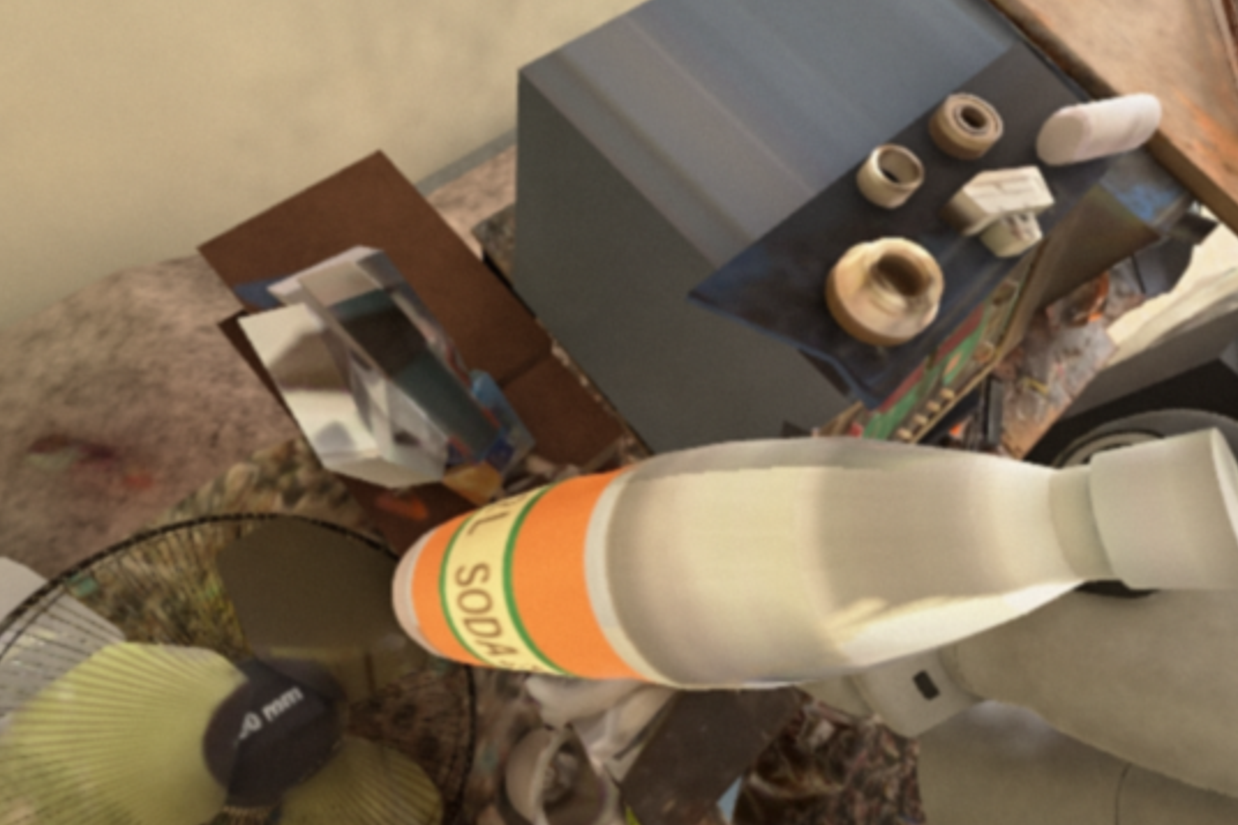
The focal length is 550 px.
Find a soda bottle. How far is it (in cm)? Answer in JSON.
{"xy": [712, 583], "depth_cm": 17.6}
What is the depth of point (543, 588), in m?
0.250
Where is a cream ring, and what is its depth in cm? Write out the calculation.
Pixel: (890, 192)
Edge pixels: (871, 200), (907, 152)
Apparent span = √((907 - 871)² + (200 - 152)²) = 60 px
Actual span ≈ 3.2 cm
Depth = focal length × actual span / apparent span = 550 × 3.2 / 60 = 29.3 cm
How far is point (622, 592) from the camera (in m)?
0.204
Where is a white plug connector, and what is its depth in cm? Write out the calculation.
Pixel: (1015, 211)
Edge pixels: (974, 177), (1036, 240)
Apparent span = √((1036 - 974)² + (240 - 177)²) = 88 px
Actual span ≈ 4.5 cm
Depth = focal length × actual span / apparent span = 550 × 4.5 / 88 = 28.1 cm
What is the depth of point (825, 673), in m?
0.175
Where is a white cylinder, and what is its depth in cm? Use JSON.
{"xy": [1119, 130], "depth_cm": 29.8}
